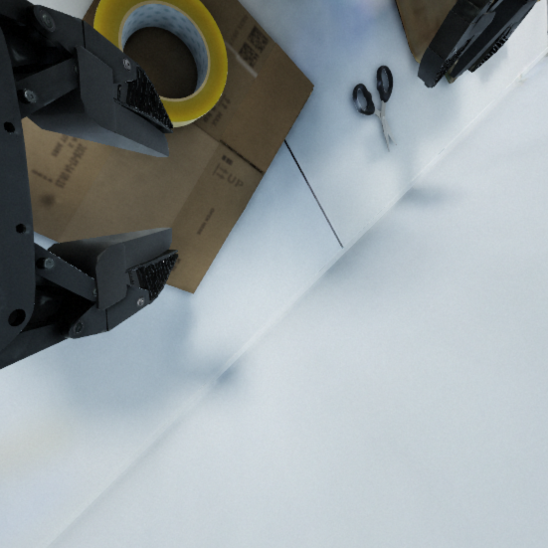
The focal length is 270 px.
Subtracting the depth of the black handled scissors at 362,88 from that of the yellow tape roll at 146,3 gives -179 millimetres.
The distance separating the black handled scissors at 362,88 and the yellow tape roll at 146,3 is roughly 308 millimetres.
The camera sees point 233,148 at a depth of 321 millimetres.
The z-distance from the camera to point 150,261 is 146 millimetres.
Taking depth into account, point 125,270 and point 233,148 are 255 millimetres apart.
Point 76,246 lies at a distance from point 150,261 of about 39 millimetres.
